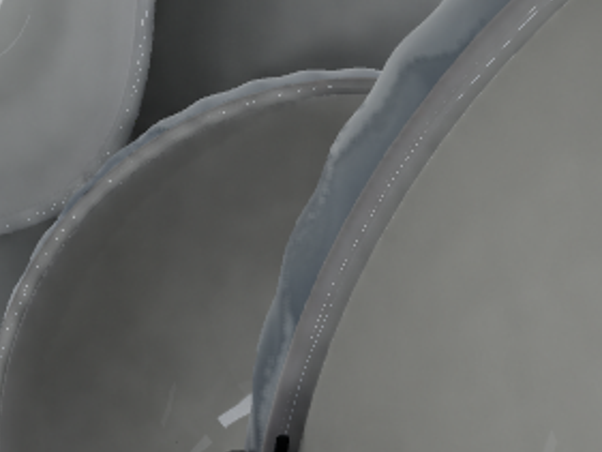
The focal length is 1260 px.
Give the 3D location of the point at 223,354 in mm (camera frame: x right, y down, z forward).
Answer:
(-16, 26, 256)

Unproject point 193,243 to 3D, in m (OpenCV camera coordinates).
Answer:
(-0.021, 0.003, 0.245)

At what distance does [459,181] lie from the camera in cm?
12.9

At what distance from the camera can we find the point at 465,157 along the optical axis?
0.420ft

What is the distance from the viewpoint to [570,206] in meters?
0.140

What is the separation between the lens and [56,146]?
0.729 ft

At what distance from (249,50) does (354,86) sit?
67 mm

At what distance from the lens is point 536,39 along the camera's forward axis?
0.398ft

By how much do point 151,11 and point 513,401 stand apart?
0.092 meters

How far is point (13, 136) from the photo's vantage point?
229 millimetres

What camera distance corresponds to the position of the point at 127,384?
0.246 metres

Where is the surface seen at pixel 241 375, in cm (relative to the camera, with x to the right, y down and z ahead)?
(-1.2, 3.0, 25.8)

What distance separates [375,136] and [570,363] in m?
0.069

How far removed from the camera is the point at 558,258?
0.142 m

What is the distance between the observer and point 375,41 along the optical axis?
0.835 ft

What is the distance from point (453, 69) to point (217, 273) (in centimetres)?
17.4

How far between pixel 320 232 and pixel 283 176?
0.155 m

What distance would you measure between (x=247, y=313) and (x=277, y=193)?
2.7 cm
